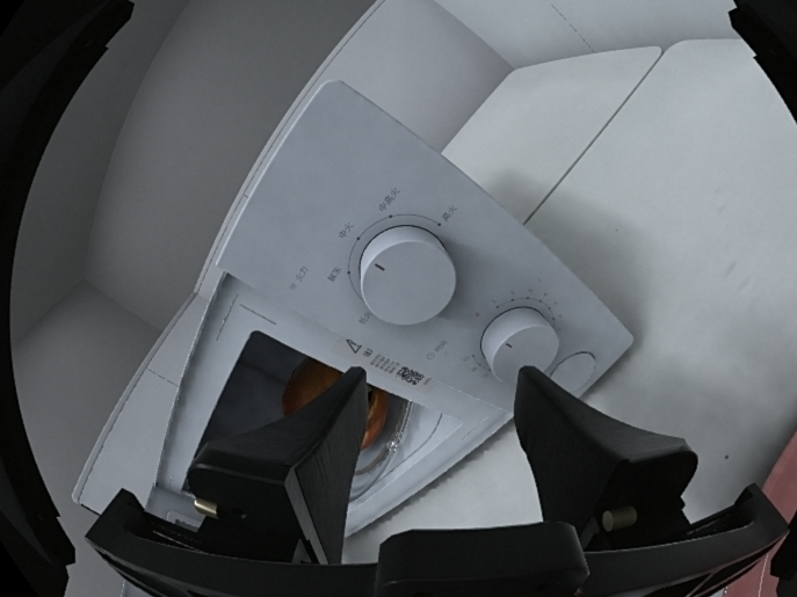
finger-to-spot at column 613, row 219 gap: 27.3 cm.
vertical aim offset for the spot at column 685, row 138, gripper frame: Up: 14.3 cm.
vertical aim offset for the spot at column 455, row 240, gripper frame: Up: 4.9 cm.
